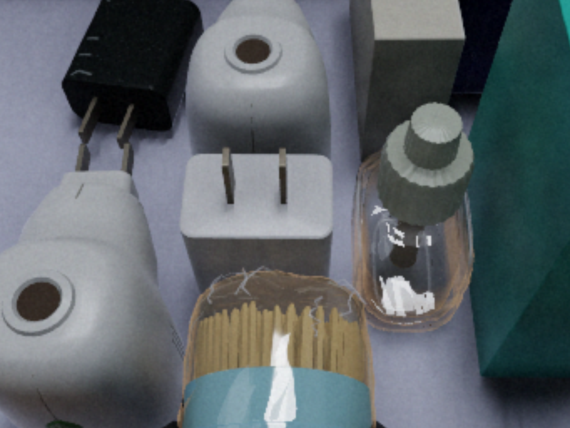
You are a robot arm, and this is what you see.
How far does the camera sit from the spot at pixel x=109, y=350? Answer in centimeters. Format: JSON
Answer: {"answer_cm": 14.1}
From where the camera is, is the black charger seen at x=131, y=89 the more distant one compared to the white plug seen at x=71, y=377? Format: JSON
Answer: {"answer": true}
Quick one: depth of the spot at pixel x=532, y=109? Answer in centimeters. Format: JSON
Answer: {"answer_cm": 14.5}
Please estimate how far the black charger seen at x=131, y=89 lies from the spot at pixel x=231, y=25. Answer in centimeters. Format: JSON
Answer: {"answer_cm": 5.0}
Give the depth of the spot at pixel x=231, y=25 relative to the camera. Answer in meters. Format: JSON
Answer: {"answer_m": 0.181}
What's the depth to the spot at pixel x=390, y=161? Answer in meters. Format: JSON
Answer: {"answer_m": 0.156}
